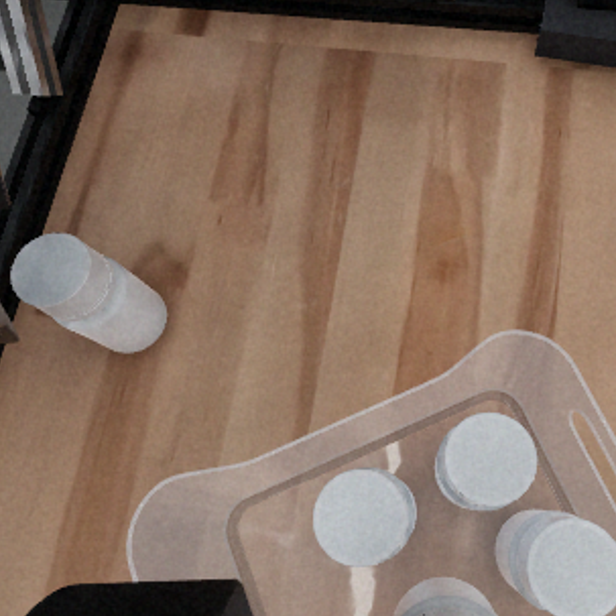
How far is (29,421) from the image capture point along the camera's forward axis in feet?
1.08

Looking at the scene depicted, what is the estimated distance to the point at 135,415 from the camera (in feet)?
1.03

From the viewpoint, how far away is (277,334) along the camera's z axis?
12.35 inches

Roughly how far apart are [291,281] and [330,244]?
0.03m

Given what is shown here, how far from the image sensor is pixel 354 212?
1.089 feet

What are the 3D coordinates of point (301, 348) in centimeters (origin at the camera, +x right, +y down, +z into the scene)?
(0.1, 2.6, 30.7)

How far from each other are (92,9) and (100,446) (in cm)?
29.4

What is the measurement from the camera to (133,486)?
300mm

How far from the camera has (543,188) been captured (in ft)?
1.01

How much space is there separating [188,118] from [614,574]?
366 mm

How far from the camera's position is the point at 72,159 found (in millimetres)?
392

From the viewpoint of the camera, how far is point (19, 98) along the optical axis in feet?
4.96

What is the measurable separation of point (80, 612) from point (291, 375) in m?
0.25

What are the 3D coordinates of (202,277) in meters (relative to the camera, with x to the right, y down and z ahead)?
(-0.059, -0.016, 0.339)

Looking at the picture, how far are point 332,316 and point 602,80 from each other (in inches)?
9.39

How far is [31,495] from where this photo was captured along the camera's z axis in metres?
0.31

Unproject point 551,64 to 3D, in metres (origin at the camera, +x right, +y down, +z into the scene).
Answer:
(0.167, -0.162, 0.340)
